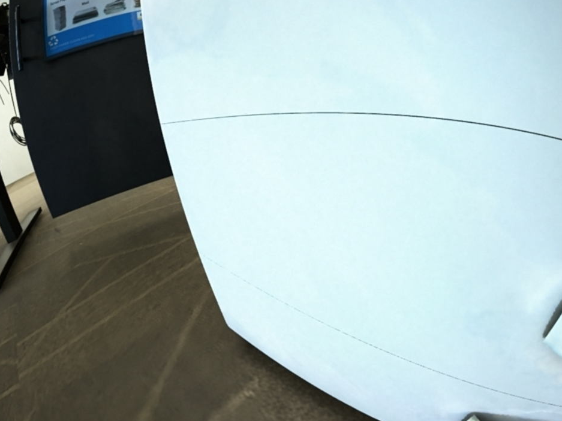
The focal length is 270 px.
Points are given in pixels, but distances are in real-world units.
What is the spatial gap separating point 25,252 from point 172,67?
0.841 m

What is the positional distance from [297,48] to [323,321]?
0.121m

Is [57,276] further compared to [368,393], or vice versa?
[57,276]

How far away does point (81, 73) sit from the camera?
1.296 feet

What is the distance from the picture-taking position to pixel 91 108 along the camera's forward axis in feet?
1.428

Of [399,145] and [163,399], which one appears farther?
[163,399]

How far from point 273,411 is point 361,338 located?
15.2 centimetres

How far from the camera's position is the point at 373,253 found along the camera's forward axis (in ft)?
0.288

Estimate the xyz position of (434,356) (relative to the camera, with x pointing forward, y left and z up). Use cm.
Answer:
(8.6, -6.4, -6.1)

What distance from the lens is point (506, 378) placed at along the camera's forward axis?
63 mm

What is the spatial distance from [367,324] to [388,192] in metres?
0.064

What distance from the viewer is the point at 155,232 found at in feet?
1.760

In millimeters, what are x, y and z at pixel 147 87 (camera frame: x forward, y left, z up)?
(482, 290, 265)

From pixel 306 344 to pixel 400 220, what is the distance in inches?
4.36

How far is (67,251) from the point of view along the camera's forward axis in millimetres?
506

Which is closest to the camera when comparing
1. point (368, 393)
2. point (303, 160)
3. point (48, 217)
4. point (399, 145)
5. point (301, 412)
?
point (399, 145)

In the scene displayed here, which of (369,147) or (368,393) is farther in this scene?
(368,393)

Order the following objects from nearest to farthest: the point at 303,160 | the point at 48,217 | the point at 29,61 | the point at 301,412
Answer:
the point at 303,160 < the point at 301,412 < the point at 29,61 < the point at 48,217

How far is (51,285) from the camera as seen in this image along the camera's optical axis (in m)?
0.385

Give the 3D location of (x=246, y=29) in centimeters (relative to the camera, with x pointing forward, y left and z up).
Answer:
(8.1, 1.3, 6.7)

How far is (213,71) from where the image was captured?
4.01 inches

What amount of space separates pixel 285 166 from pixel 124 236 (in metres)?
0.575

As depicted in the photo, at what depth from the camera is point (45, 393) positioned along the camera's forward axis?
0.595 ft
